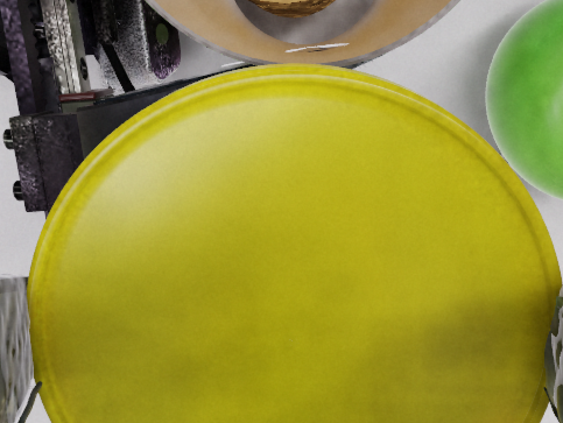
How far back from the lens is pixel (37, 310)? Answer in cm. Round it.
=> About 10 centimetres
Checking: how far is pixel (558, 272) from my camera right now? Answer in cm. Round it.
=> About 9 centimetres
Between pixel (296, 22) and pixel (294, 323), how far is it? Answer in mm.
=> About 233 millimetres
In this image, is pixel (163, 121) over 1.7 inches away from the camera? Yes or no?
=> Yes
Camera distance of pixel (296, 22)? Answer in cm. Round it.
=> About 31 centimetres
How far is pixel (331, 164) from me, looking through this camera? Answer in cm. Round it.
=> About 9 centimetres
